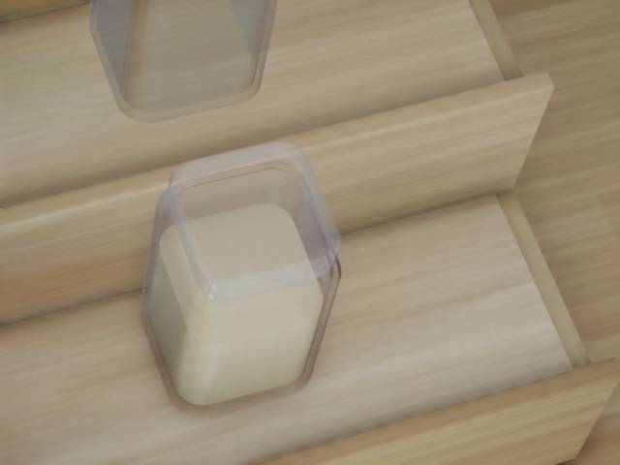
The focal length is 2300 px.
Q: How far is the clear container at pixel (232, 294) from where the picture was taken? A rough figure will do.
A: 0.85 meters
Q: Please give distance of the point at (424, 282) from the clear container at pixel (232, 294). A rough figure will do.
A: 0.15 meters
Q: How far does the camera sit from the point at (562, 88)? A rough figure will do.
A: 1.12 meters
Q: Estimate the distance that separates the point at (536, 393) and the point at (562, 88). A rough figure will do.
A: 0.23 meters
